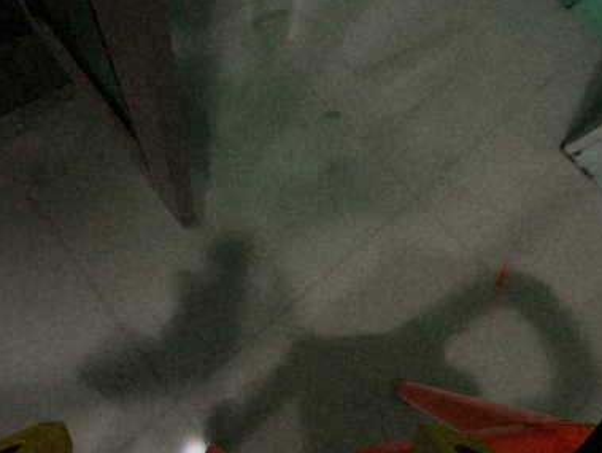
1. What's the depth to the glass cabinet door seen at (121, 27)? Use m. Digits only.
0.222
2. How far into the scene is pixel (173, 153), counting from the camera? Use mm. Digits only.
341
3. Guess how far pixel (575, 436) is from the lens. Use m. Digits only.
0.298
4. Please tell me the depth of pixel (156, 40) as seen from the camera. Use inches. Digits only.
8.8
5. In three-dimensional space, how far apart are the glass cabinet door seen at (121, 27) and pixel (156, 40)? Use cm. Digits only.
2.3
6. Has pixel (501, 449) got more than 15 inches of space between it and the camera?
No.
